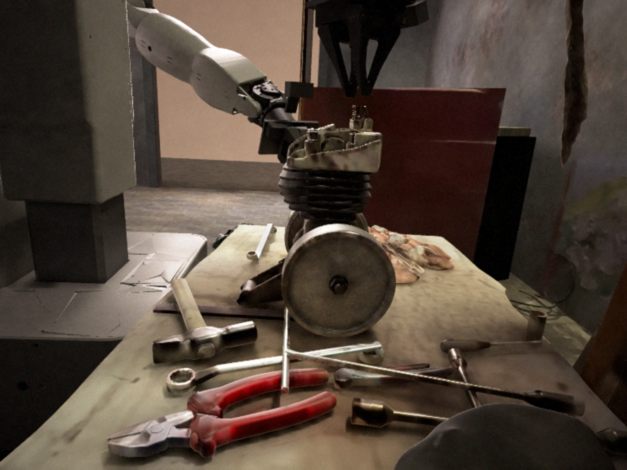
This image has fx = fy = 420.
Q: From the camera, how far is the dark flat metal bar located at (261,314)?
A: I'd say 52.1 centimetres.
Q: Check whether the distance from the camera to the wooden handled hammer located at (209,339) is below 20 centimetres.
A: No.
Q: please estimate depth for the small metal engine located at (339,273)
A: Close to 46.9 centimetres.
